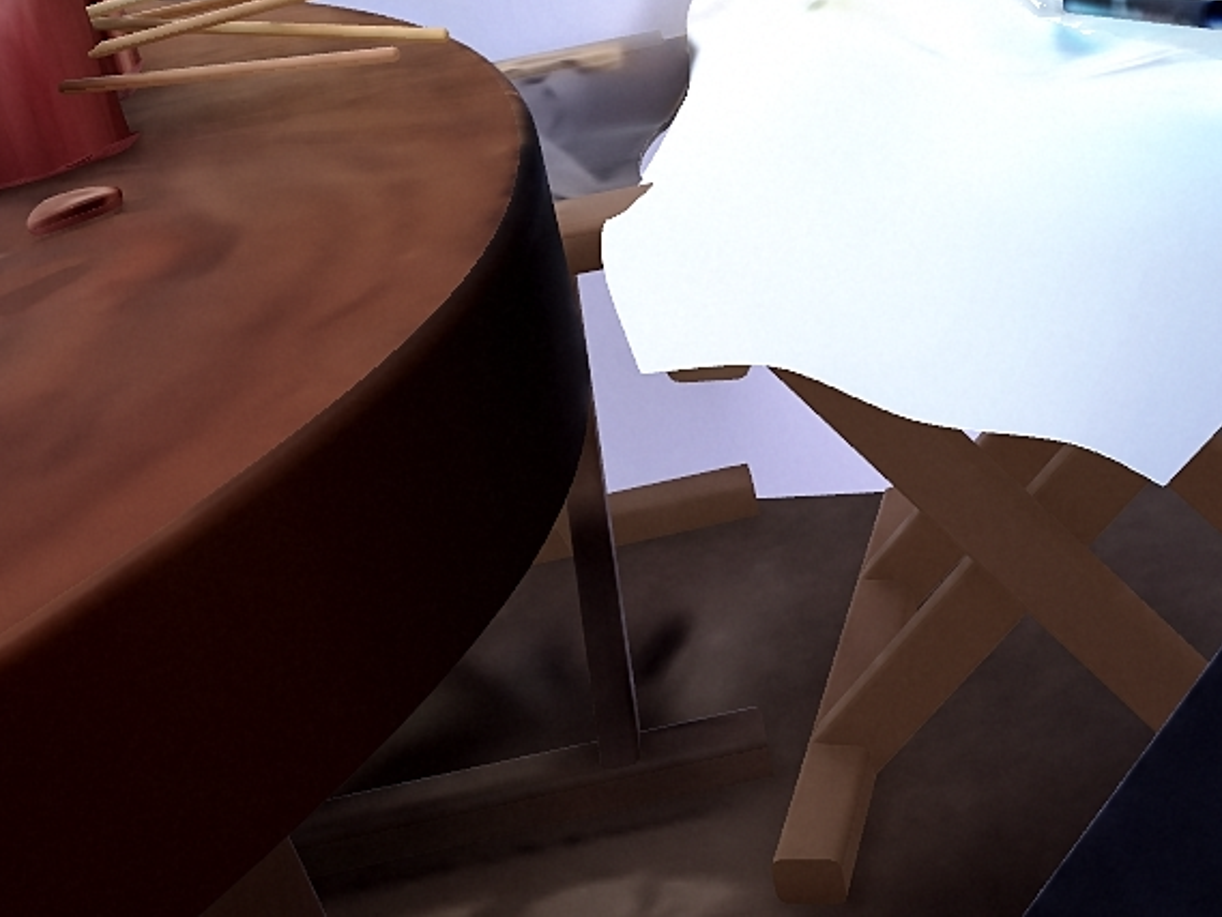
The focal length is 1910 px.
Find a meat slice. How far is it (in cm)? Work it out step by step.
Location: (97, 200)
Endpoints: (28, 223), (120, 190)
Size in the image = sqrt((120 - 28)^2 + (223 - 190)^2) = 98 px
Real size: about 1.7 cm
Distance from the camera = focal length * real size / size in the image = 1910 * 1.7 / 98 = 33.1 cm
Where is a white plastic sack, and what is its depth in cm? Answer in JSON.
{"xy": [885, 142], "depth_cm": 64.9}
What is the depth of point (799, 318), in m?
0.546
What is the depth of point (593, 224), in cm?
65.4
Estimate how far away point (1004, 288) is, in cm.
53.0
